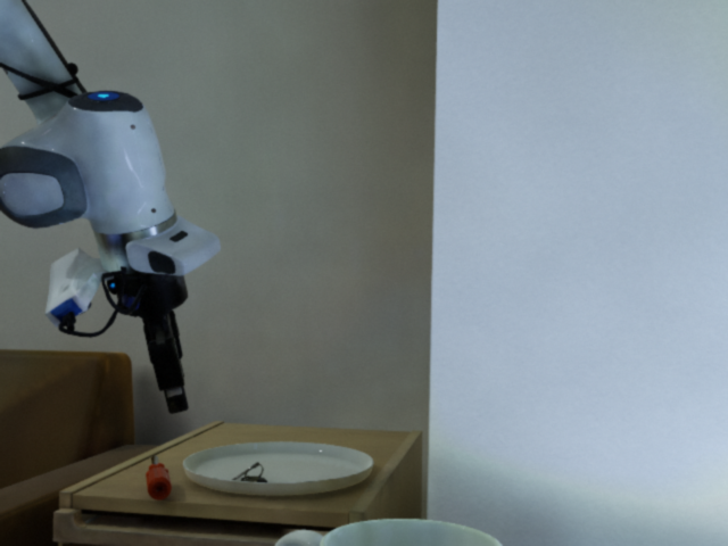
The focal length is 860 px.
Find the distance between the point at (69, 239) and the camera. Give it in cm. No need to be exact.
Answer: 188cm.
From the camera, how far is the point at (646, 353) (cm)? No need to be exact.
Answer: 73cm.
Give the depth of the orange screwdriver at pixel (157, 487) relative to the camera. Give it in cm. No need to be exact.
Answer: 105cm.
